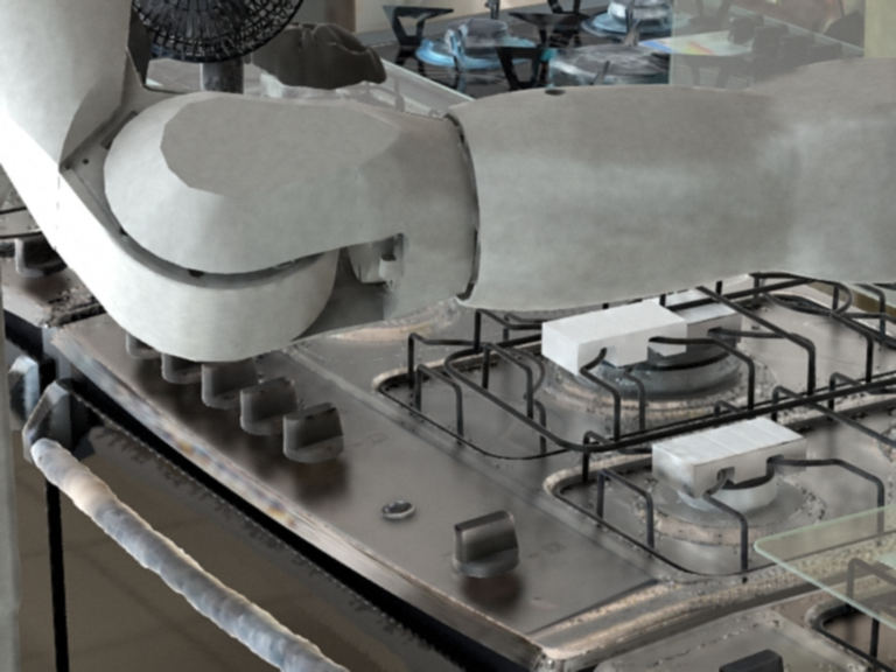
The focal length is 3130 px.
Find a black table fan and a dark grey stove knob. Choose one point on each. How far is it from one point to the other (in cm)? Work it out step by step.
Black table fan: pixel (223, 76), depth ≈ 275.9 cm
Dark grey stove knob: pixel (495, 541), depth ≈ 197.9 cm
Gap across the image ≈ 42.5 cm
Depth gap = 275.9 - 197.9 = 78.0 cm
Straight-line distance = √(gap across the image² + depth gap²) = √(42.5² + 78.0²) = 88.8 cm
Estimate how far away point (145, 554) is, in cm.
223.6
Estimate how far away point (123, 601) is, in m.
2.425
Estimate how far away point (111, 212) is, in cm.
142.3
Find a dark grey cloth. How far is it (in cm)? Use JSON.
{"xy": [336, 60], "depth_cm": 291.6}
